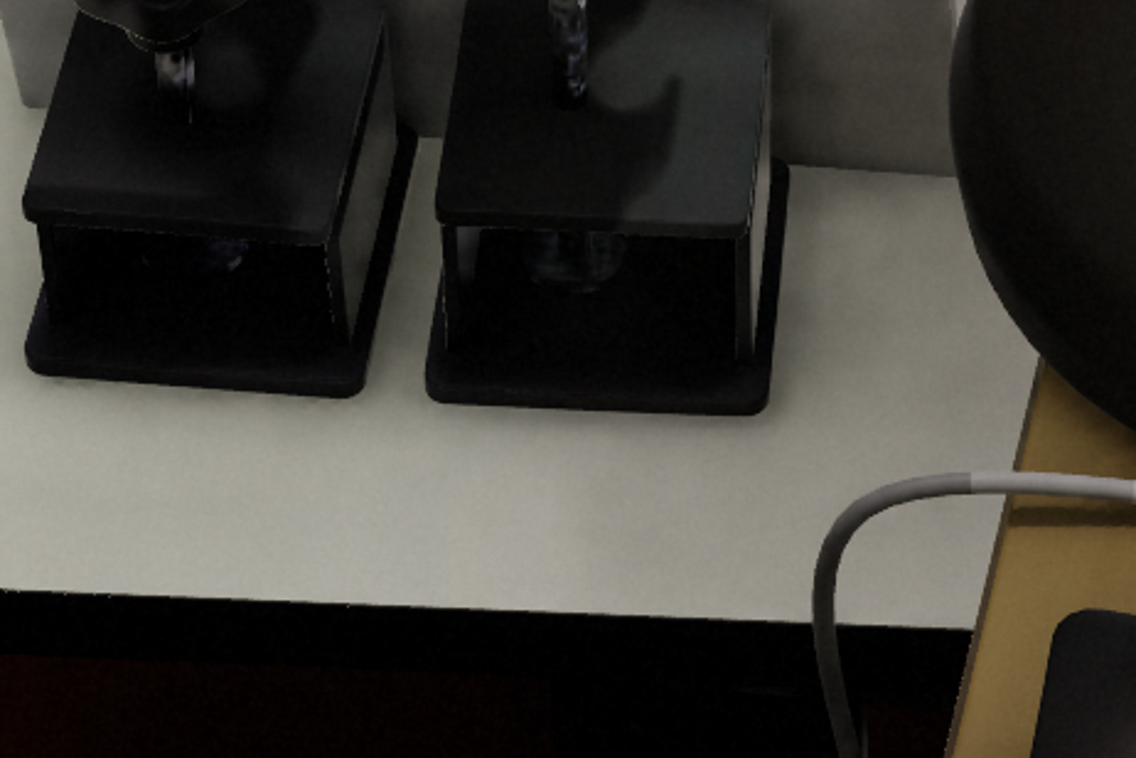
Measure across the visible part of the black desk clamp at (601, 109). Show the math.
Real size ≈ 8.2 cm
Endpoints: (450, 100), (769, 121)
Apparent size = √((769 − 450)² + (121 − 100)²) = 320 px
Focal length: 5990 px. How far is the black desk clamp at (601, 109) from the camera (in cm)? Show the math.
Depth = focal length × real size ÷ apparent size = 5990 × 8.2 ÷ 320 = 153.5 cm
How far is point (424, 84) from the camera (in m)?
1.60
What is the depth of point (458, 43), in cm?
158.8
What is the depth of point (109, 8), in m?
1.49
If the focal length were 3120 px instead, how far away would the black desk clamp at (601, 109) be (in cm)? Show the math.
Depth = focal length × real size ÷ apparent size = 3120 × 8.2 ÷ 320 = 79.9 cm
